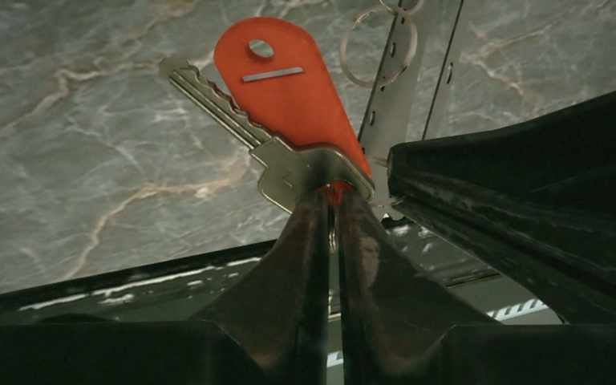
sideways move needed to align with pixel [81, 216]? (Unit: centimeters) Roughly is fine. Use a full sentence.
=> Compared with the fingertips, pixel [81, 216] sits off to the side by 10 centimeters left.
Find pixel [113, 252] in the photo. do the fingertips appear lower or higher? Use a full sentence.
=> The fingertips are higher in the photo.
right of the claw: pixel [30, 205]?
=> No.
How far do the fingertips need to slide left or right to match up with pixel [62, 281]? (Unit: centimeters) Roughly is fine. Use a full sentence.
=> The arm's lateral step to align the jaws with pixel [62, 281] is 12 centimeters left.
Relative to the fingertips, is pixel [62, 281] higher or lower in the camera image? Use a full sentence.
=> Pixel [62, 281] is lower in the camera image.
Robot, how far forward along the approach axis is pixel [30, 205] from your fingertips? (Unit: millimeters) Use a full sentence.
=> In the pointing direction, the distance still to close between the jaws and pixel [30, 205] is 64 millimeters.
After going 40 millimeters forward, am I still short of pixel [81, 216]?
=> Yes.
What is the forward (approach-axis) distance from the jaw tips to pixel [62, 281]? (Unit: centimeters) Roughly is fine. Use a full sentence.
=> The fingertips would come level with pixel [62, 281] after a forward move of 6 centimeters.
